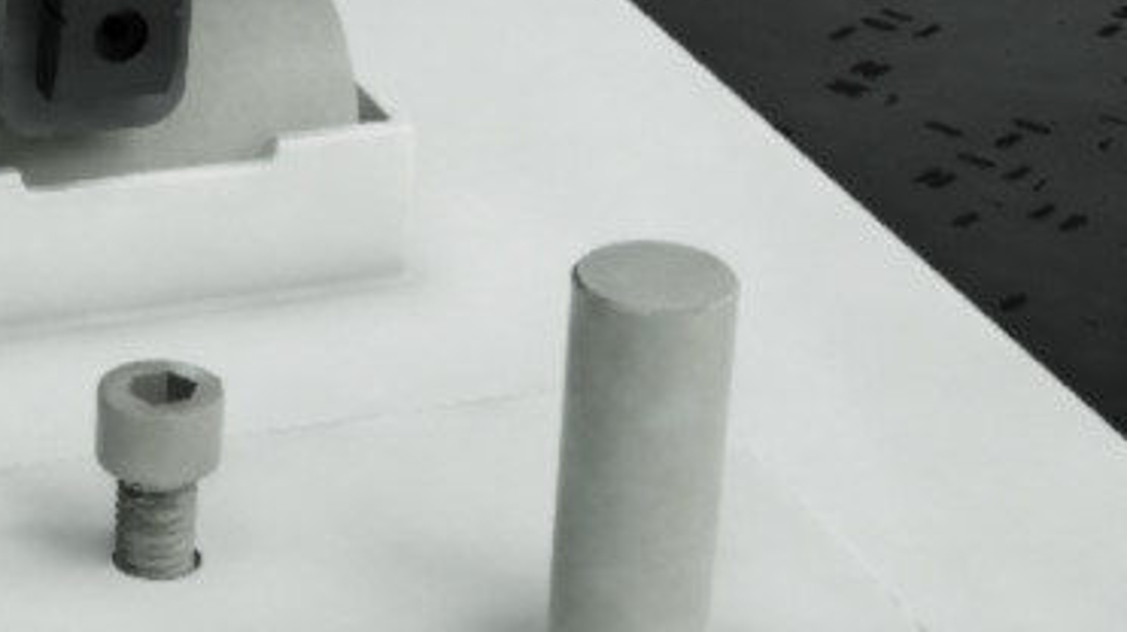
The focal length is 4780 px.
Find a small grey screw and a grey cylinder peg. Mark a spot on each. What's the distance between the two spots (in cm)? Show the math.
Small grey screw: pixel (153, 405), depth: about 48.3 cm
Grey cylinder peg: pixel (669, 402), depth: about 45.3 cm
Difference across the image: about 5.0 cm
Depth difference = 48.3 - 45.3 = 3.0 cm
Total distance = sqrt(difference across the image^2 + depth difference^2) = sqrt(5.0^2 + 3.0^2) = 5.8 cm
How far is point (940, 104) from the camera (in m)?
0.640
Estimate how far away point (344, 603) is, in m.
0.479
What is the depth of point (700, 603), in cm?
46.4
